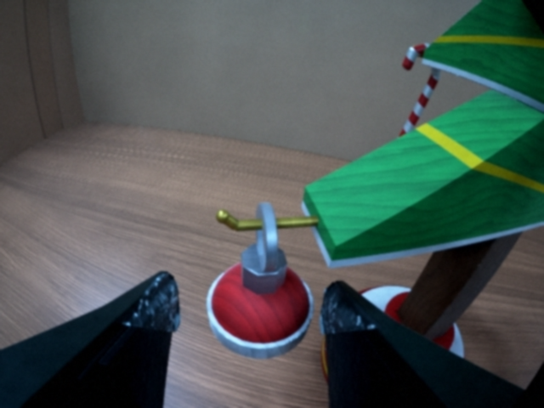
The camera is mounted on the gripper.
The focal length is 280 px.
Operator: Please give the three-axis offset from the jaws to the candy cane at pixel [411, 118]. No need to be exact. Spell it out.
Robot: nine centimetres to the right / five centimetres up / eight centimetres forward
Operator: Exercise: find the lateral displacement from the fingertips to the surface at [348, 48]. No need to be exact. Spell it out.
Robot: thirteen centimetres to the right
Operator: Would the gripper still be short of the surface at [44, 246] after advancing 6 centimetres in the direction it points?
Robot: yes
Operator: In this image, is the surface at [356, 281] less than 10 centimetres from the tips of the fingers?
Robot: no
